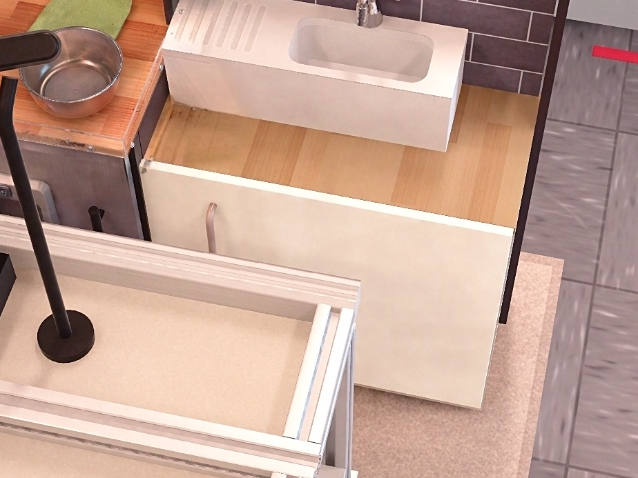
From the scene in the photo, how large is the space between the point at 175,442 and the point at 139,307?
0.195m

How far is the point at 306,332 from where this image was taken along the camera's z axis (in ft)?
4.897

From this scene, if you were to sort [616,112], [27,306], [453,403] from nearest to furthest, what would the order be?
[27,306] < [453,403] < [616,112]

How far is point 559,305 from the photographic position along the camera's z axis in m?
2.063

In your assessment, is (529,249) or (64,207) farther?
(529,249)

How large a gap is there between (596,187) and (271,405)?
925 mm

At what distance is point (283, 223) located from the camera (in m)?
1.683

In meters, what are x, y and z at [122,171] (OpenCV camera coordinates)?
(-0.230, -0.079, 1.642)

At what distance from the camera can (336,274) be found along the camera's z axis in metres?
1.745

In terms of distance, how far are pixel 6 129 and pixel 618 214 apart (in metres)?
1.208

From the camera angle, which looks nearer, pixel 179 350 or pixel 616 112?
pixel 179 350

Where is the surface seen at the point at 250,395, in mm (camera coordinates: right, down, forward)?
(-71, 162, 1449)

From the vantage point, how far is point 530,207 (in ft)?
7.109

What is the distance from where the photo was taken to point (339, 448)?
1.659 m

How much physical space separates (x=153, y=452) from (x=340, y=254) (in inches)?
16.71

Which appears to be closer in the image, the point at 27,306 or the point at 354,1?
the point at 27,306

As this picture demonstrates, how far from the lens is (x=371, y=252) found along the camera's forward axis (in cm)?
168.9

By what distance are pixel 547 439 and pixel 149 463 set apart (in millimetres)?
721

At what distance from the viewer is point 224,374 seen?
146.3 cm

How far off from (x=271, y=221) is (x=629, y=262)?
674 millimetres

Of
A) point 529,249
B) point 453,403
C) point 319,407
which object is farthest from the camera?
point 529,249

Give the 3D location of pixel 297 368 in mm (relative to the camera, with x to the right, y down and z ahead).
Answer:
(-22, 136, 1467)

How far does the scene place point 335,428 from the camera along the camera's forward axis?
1621 millimetres
